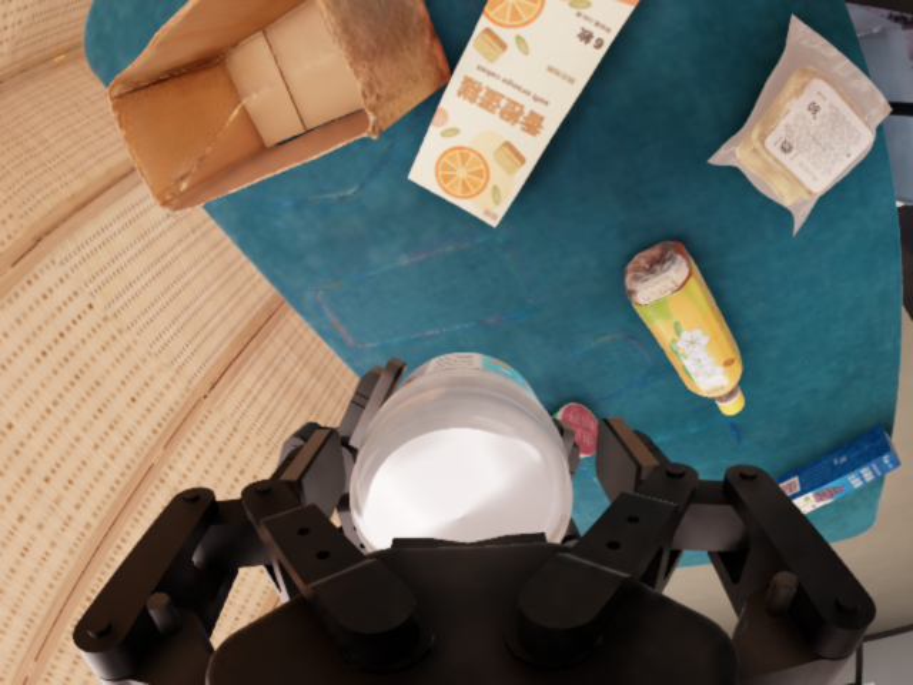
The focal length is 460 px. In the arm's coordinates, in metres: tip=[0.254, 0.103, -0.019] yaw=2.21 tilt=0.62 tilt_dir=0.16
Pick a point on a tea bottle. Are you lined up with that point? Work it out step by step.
Tea bottle: at (698, 360)
Where the gripper would land if lowered vertically: (497, 365)
Gap right in the image ≈ 0.144 m
Gap up in the image ≈ -0.153 m
Image right, in the arm's axes = (cos(yaw), sin(yaw)) = (cos(2.21), sin(2.21)) = (-0.597, 0.803)
Image up, in the arm's axes = (-sin(yaw), cos(yaw)) = (-0.803, -0.597)
Move = gap right × image right + gap up × image up = 0.144 × (-0.597, 0.803) + (-0.153) × (-0.803, -0.597) = (0.037, 0.207) m
New position = tip + move = (0.254, 0.103) + (0.037, 0.207) = (0.291, 0.310) m
Length of the move = √(0.037² + 0.207²) = 0.210 m
Lined up (within 0.02 m)? 0.210 ≥ 0.02, so no
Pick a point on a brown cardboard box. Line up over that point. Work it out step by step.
Brown cardboard box: at (325, 69)
Where the gripper would land if lowered vertically: (497, 365)
Gap right in the image ≈ -0.217 m
Gap up in the image ≈ 0.074 m
Image right, in the arm's axes = (cos(yaw), sin(yaw)) = (cos(2.21), sin(2.21)) = (-0.597, 0.803)
Image up, in the arm's axes = (-sin(yaw), cos(yaw)) = (-0.803, -0.597)
Move = gap right × image right + gap up × image up = -0.217 × (-0.597, 0.803) + 0.074 × (-0.803, -0.597) = (0.070, -0.218) m
New position = tip + move = (0.254, 0.103) + (0.070, -0.218) = (0.324, -0.115) m
Length of the move = √(0.070² + (-0.218)²) = 0.229 m
Lined up to begin with (within 0.02 m)? 0.229 ≥ 0.02, so no
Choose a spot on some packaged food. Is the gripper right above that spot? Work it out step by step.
Packaged food: at (806, 126)
Where the gripper would land if lowered vertically: (497, 365)
Gap right in the image ≈ 0.174 m
Gap up in the image ≈ 0.069 m
Image right, in the arm's axes = (cos(yaw), sin(yaw)) = (cos(2.21), sin(2.21)) = (-0.597, 0.803)
Image up, in the arm's axes = (-sin(yaw), cos(yaw)) = (-0.803, -0.597)
Move = gap right × image right + gap up × image up = 0.174 × (-0.597, 0.803) + 0.069 × (-0.803, -0.597) = (-0.159, 0.099) m
New position = tip + move = (0.254, 0.103) + (-0.159, 0.099) = (0.095, 0.202) m
Length of the move = √((-0.159)² + 0.099²) = 0.187 m
Lined up (within 0.02 m)? 0.187 ≥ 0.02, so no
